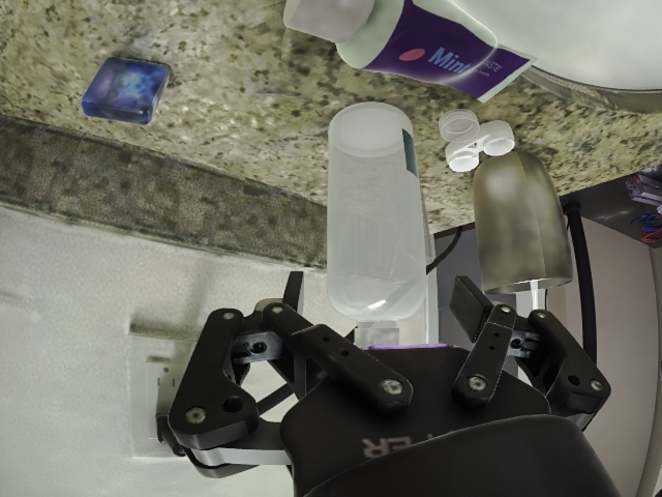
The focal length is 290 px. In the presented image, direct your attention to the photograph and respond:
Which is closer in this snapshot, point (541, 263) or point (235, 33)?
point (235, 33)

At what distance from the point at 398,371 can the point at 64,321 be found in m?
0.237

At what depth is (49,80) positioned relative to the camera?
0.360ft

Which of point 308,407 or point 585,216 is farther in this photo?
point 585,216

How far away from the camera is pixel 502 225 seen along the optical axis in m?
0.192

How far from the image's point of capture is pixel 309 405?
0.071 m

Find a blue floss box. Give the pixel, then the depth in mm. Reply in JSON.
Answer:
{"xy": [144, 83], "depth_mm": 120}

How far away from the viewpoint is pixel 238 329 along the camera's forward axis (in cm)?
10.0

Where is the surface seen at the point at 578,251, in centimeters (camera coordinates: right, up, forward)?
(55.5, -0.6, 49.3)

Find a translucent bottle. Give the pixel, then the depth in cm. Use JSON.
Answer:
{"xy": [370, 239], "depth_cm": 14.6}

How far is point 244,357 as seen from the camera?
4.20 inches

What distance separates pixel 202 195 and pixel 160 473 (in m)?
0.249

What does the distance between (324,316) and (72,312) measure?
0.800 ft

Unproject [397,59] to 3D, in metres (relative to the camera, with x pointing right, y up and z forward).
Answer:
(0.026, 0.073, 0.095)

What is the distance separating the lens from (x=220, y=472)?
2.50 inches

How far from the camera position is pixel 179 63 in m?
0.131

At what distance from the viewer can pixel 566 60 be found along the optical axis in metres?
0.147

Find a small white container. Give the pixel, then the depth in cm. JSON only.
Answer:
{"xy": [489, 139], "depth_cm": 17.5}

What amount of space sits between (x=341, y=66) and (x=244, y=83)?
0.196 ft

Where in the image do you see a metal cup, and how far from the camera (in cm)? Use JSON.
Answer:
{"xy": [525, 210], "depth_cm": 18.1}

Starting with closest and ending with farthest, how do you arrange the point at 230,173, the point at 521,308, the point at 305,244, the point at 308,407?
the point at 308,407
the point at 230,173
the point at 305,244
the point at 521,308
